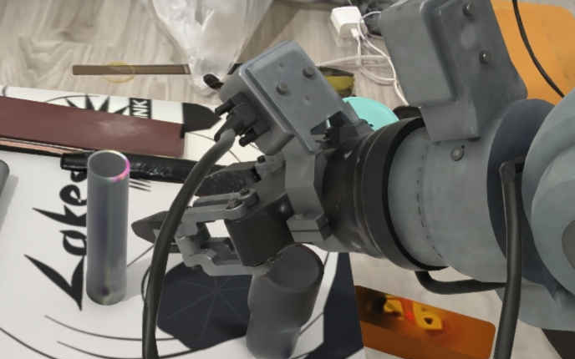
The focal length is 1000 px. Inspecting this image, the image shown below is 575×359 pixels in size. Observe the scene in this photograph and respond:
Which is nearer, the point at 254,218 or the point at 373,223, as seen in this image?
the point at 373,223

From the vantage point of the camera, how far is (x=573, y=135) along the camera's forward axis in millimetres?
351

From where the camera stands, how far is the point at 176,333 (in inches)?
26.37

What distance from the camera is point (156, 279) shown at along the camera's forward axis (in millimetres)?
335

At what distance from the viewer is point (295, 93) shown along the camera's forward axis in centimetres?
46.9

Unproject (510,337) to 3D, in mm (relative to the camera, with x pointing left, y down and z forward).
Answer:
(-79, 56, 356)

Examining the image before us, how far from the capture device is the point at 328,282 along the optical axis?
0.727 meters

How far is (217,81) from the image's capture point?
4.396ft

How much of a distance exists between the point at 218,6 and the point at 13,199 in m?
0.721

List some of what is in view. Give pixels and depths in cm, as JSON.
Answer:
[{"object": "orange block", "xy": [453, 350], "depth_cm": 104.9}, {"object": "translucent plastic bag", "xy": [222, 18], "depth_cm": 138.3}, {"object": "long maroon slab", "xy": [74, 131], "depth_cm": 78.7}]

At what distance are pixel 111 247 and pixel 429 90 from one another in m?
0.308

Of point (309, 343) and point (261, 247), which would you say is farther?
point (309, 343)

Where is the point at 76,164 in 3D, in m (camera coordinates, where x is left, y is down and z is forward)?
(0.162, -0.012, 0.763)

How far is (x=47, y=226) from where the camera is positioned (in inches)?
28.31

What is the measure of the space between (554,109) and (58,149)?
48.6 cm

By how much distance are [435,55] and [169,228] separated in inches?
4.82

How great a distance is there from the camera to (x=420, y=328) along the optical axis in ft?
3.484
